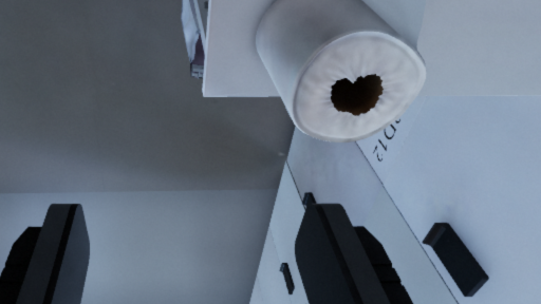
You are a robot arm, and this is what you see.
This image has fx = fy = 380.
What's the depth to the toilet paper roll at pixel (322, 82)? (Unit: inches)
Roughly 11.4 in.
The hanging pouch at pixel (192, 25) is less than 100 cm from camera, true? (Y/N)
Y
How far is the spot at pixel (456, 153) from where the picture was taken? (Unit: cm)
About 70.2 cm.
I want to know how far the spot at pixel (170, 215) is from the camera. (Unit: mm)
It's 1610 mm away.
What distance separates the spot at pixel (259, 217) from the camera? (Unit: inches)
Looks like 68.4 in.
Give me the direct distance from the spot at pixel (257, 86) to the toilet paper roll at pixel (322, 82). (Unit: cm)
Looks like 12.6 cm.
